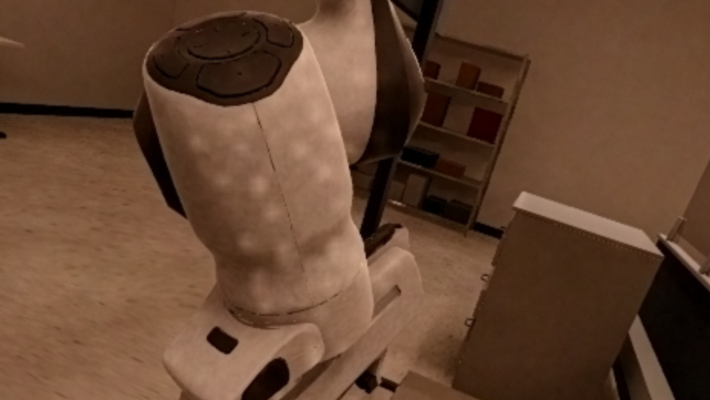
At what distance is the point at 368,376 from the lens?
415 mm

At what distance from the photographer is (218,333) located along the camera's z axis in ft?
0.966

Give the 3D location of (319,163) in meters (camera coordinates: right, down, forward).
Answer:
(-0.015, -0.015, 0.247)

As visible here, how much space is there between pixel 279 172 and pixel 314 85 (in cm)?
4.2

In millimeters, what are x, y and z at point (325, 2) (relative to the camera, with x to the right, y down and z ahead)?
(-16, -119, 344)

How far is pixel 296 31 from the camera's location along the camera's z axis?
0.252 metres

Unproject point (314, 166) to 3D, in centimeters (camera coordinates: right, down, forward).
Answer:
(-1.7, -1.4, 24.5)

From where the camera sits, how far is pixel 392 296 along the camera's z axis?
0.385m

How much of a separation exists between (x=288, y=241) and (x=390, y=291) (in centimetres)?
14.8

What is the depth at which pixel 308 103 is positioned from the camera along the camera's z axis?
237mm

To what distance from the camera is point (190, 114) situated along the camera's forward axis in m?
0.225

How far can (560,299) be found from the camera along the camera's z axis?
2122 mm

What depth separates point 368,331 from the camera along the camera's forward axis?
369 mm

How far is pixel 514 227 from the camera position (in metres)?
2.163
